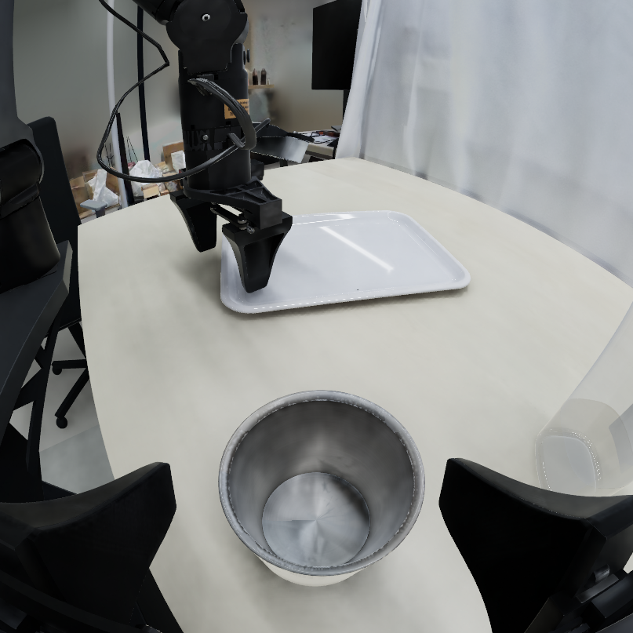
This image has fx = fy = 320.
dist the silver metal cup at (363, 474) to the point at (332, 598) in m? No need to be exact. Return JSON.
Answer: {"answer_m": 0.07}
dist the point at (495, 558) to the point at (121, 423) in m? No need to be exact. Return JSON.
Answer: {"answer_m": 0.22}
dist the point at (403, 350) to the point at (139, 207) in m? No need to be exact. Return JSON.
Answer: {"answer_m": 0.53}
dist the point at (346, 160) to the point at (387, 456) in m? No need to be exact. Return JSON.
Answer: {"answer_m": 0.79}
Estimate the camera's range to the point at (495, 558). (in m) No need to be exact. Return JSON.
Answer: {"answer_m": 0.06}
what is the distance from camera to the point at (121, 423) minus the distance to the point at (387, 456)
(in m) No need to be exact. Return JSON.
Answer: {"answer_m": 0.07}
